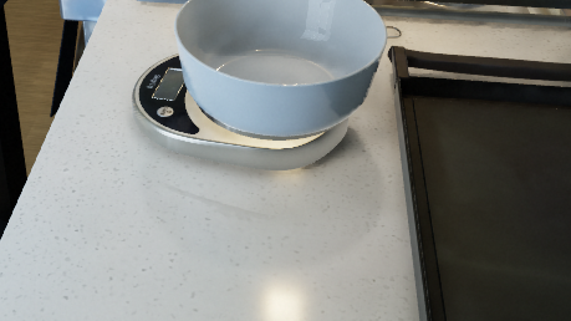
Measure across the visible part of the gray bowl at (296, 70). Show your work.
Physical span ≈ 16.0 cm
Opposite edges: (179, 56), (381, 56)
Apparent span = 381 − 179 = 202 px
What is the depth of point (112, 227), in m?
0.59
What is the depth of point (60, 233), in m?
0.58
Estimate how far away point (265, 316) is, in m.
0.52
